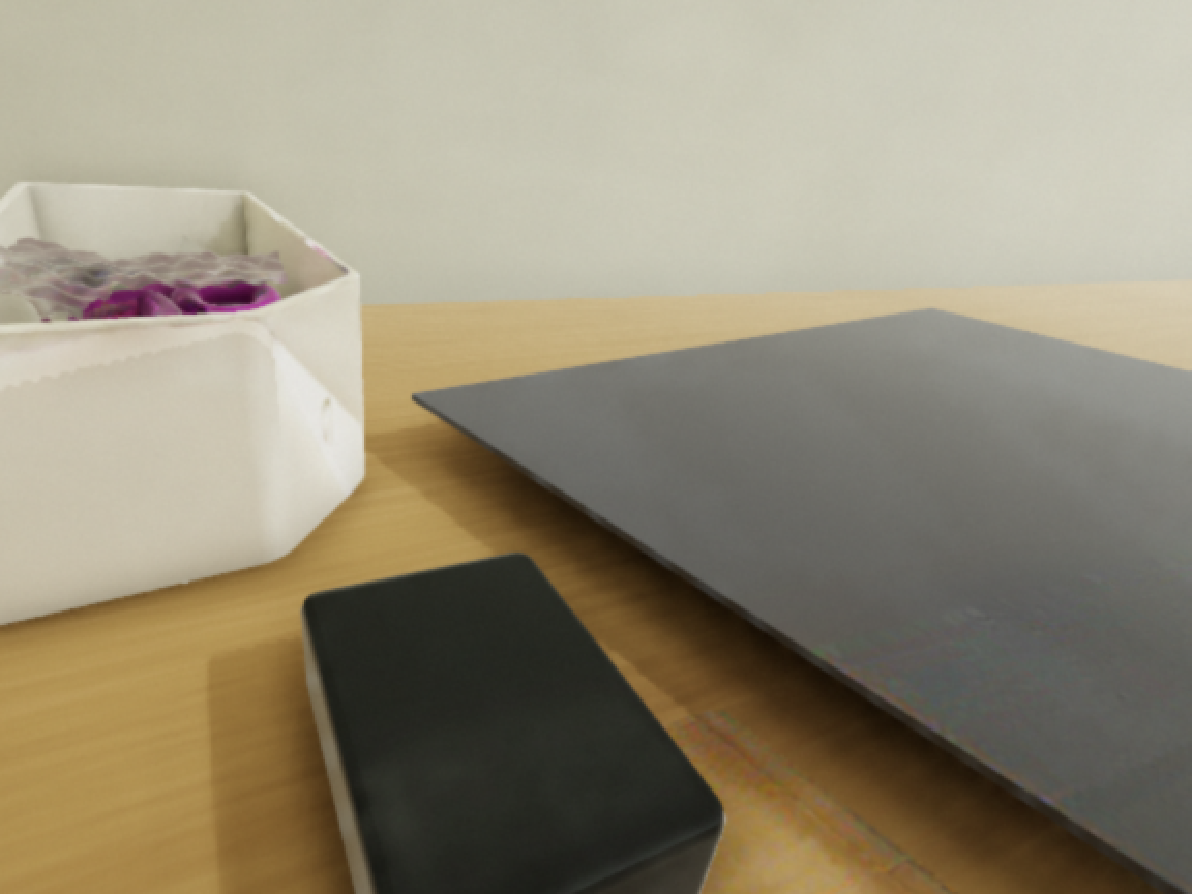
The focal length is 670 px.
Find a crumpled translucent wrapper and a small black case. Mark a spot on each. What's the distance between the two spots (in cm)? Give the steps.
Crumpled translucent wrapper: pixel (36, 280), depth ≈ 15.2 cm
Small black case: pixel (518, 766), depth ≈ 8.6 cm
Offset across the image ≈ 13.8 cm
Depth offset = 15.2 - 8.6 = 6.6 cm
Distance = √(offset across the image² + depth offset²) = √(13.8² + 6.6²) = 15.3 cm
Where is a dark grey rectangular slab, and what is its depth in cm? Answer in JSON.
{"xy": [992, 470], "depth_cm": 18.8}
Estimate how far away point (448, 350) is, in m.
0.295
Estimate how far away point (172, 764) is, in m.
0.104
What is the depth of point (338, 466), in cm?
16.9
